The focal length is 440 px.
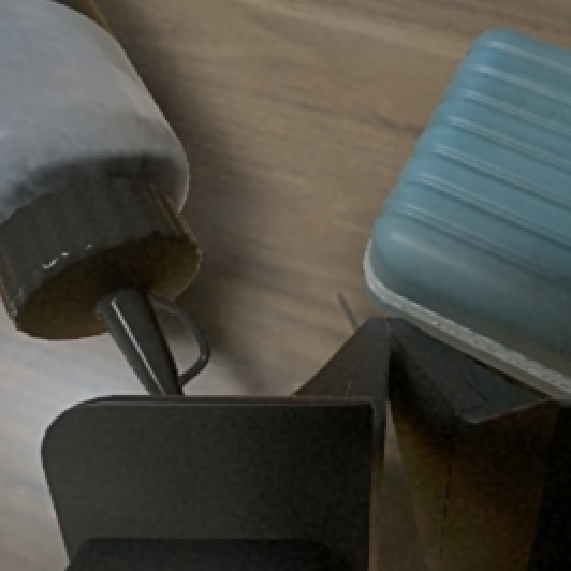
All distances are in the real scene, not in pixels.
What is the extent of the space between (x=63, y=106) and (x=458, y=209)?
85 mm

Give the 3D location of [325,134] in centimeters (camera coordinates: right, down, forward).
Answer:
(1.6, -5.5, 15.3)

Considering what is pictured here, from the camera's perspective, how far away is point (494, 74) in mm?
96

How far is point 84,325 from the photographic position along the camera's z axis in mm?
112

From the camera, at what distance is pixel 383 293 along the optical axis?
0.11m

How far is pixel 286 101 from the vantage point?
159 mm

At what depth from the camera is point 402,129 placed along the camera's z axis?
5.88 inches

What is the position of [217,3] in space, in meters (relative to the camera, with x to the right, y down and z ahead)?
(-0.026, -0.117, 0.178)

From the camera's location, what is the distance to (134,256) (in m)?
0.10

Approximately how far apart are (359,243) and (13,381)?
0.11 metres

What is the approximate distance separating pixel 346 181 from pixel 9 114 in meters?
0.09

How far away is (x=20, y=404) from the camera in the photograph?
139 mm

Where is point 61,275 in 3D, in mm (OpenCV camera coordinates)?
(-43, -3, 93)

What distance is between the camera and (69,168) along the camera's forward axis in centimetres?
9.7

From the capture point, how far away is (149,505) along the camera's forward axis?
0.04m

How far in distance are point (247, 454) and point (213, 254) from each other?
0.11 meters
